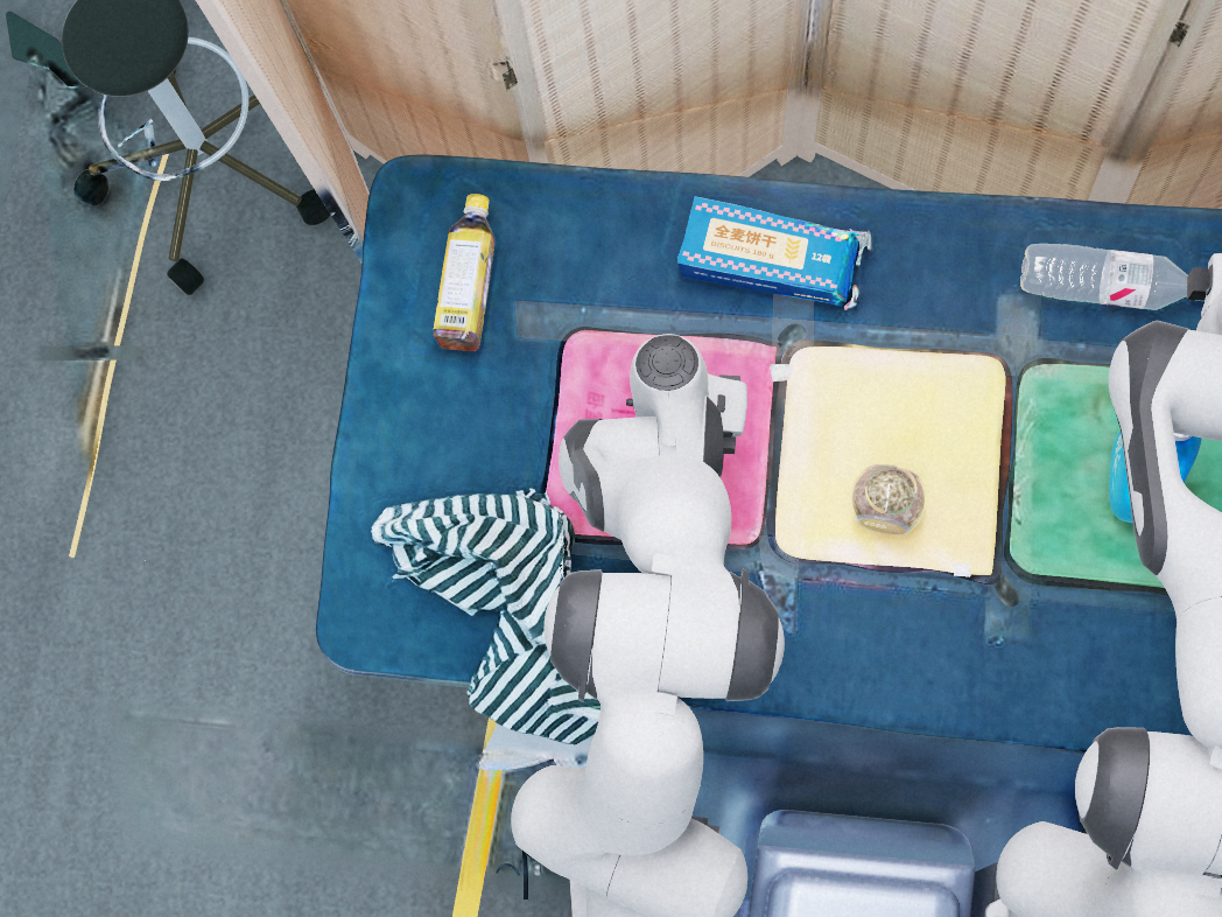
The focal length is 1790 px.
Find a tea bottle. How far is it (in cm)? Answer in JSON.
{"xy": [473, 230], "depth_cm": 239.3}
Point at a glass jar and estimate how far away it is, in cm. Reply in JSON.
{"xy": [897, 499], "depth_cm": 218.6}
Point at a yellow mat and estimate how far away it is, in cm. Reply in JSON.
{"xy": [975, 417], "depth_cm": 228.6}
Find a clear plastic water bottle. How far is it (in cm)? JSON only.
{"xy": [1126, 272], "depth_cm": 224.0}
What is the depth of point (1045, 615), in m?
2.213
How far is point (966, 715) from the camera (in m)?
2.195
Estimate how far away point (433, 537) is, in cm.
231.1
